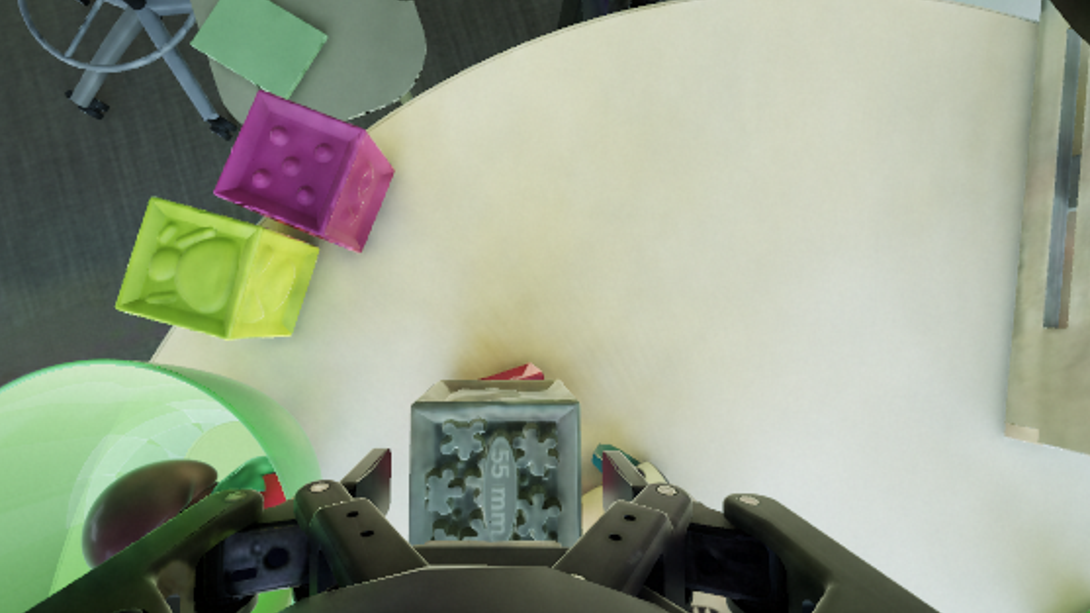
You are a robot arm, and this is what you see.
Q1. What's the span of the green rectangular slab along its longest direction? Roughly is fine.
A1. 10 in

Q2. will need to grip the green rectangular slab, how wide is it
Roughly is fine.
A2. 7 in

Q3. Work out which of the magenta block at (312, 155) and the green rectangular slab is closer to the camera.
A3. the magenta block

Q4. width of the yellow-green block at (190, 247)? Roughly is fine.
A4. 2 in

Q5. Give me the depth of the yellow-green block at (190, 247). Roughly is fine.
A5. 8 in

